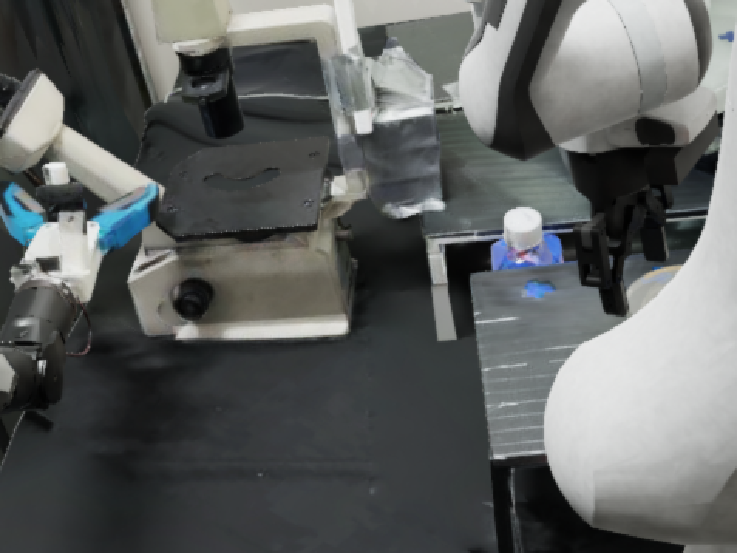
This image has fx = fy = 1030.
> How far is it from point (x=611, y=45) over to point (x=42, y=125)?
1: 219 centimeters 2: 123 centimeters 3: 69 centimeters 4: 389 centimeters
3
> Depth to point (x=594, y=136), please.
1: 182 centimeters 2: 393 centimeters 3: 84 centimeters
3
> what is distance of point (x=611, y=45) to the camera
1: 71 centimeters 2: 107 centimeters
1
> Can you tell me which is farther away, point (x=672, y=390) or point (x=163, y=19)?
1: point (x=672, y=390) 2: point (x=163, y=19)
2
